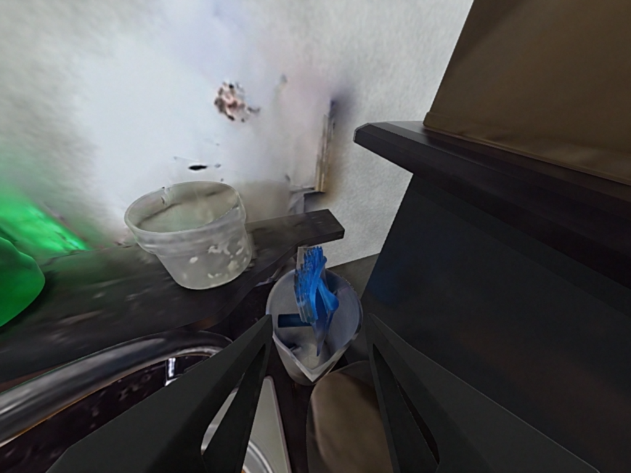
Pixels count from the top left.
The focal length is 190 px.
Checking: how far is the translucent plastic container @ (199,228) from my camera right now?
14.0 cm
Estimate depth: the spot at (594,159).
6.9 cm
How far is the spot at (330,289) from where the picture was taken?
22.7 cm
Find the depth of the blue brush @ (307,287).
11.6 cm
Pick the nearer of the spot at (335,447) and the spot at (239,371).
the spot at (239,371)
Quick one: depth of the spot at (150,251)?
14.4 cm
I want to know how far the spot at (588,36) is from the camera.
6.6 cm
